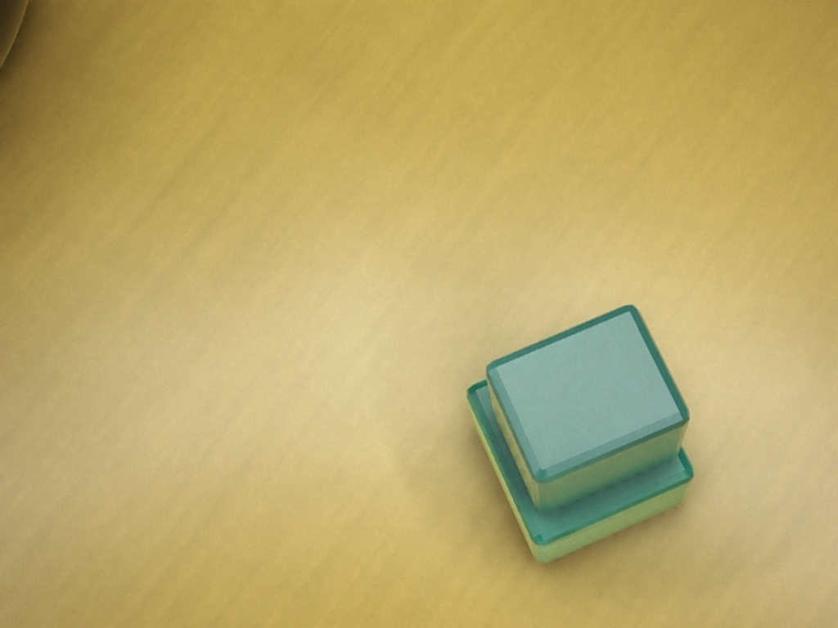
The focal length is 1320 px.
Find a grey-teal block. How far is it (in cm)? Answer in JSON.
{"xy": [602, 372], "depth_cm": 24.7}
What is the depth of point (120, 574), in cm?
30.7
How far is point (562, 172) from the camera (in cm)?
32.8
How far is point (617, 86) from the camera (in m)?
0.334
